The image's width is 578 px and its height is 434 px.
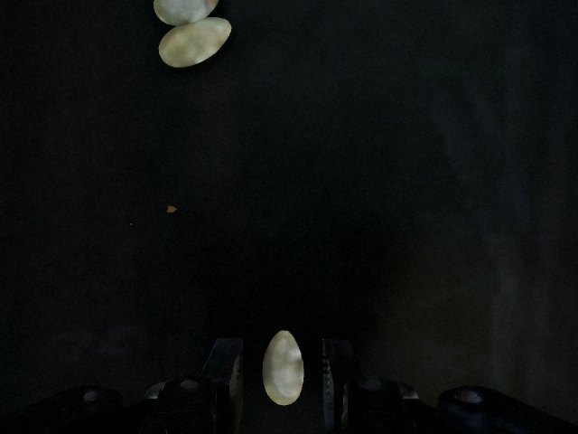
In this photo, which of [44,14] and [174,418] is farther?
[44,14]

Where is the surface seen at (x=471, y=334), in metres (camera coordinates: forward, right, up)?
(0.165, 0.055, -0.035)

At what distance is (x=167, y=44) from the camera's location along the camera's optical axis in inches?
6.17

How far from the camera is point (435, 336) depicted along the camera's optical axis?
165 mm

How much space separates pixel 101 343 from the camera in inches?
6.50

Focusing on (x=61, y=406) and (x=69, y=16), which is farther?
(x=69, y=16)

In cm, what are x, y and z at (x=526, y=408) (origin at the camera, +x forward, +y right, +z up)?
(10.2, 4.4, -3.6)

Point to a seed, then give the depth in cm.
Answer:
(280,353), 16.2 cm

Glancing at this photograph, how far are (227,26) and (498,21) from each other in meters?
0.08

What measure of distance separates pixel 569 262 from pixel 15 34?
176 mm

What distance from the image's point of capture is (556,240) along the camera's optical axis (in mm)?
164

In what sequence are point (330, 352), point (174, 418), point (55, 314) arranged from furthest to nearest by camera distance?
point (55, 314), point (330, 352), point (174, 418)

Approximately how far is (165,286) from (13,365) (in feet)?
0.17

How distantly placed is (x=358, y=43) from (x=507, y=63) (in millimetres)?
44

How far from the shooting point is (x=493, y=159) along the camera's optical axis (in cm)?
16.2

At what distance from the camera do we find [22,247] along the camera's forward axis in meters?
0.16

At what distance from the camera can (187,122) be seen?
0.16 metres

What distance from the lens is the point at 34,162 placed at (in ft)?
0.53
